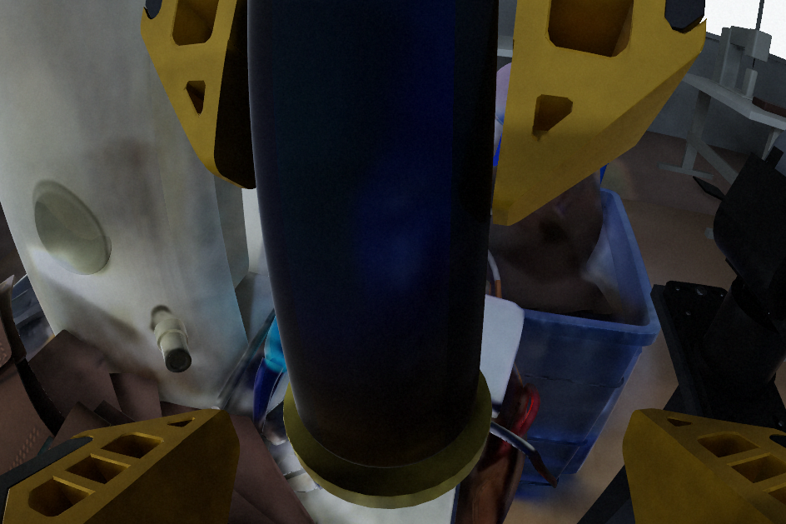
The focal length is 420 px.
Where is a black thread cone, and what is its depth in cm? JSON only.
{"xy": [367, 43], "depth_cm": 4.2}
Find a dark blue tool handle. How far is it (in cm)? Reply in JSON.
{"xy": [265, 387], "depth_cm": 24.3}
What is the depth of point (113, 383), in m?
0.18
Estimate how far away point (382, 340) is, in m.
0.07
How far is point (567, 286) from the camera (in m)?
0.73
